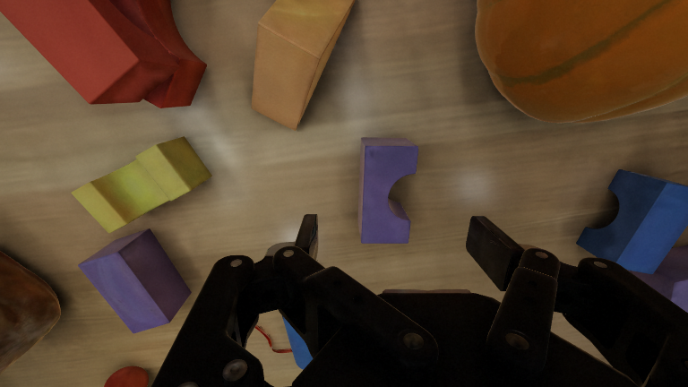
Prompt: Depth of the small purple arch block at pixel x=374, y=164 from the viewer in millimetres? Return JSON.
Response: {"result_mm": 191}

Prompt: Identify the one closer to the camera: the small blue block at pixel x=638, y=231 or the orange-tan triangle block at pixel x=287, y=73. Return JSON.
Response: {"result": "orange-tan triangle block"}

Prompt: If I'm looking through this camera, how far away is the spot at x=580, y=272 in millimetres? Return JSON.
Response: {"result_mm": 105}

